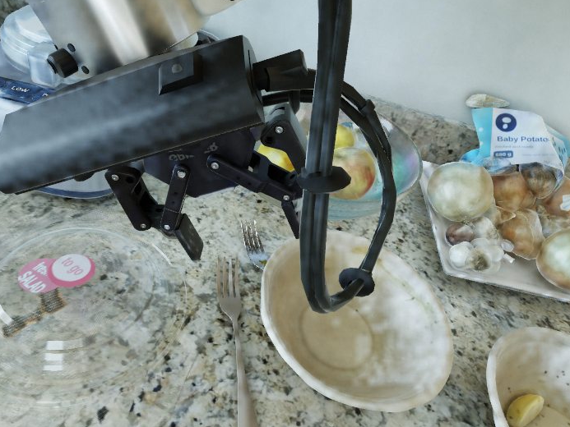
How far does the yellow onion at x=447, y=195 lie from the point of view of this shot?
Roughly 60.0 cm.
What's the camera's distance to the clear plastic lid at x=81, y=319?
Roughly 35.3 cm.
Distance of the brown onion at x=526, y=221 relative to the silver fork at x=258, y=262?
Roughly 40.1 cm.
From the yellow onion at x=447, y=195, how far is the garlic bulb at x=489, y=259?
Roughly 10.8 cm.
